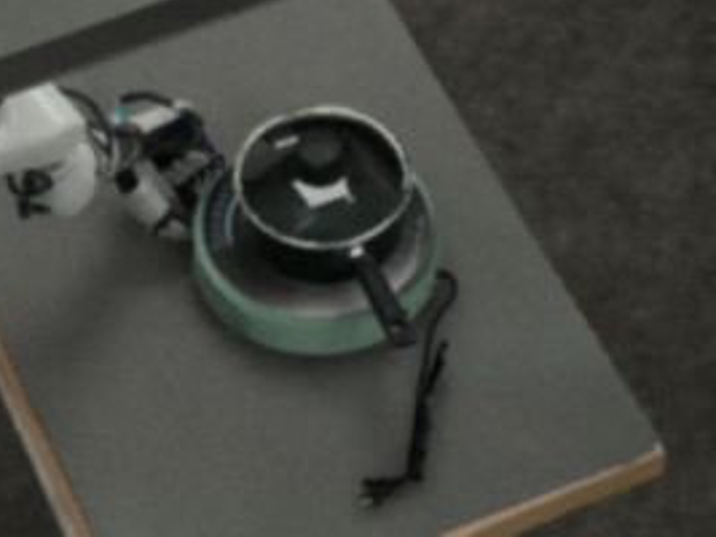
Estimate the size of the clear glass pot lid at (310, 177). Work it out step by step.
Physical size ≈ 19.2 cm
Edge pixels: (233, 177), (409, 177)
Apparent size = 409 - 233 = 176 px
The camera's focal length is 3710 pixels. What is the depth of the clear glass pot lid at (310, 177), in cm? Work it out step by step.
Depth = focal length * physical size / apparent size = 3710 * 19.2 / 176 = 404.7 cm
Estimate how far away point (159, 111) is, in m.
4.103
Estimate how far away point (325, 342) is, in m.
4.055
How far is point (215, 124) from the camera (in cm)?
430.3
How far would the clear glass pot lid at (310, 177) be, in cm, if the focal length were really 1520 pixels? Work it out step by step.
Depth = focal length * physical size / apparent size = 1520 * 19.2 / 176 = 165.8 cm
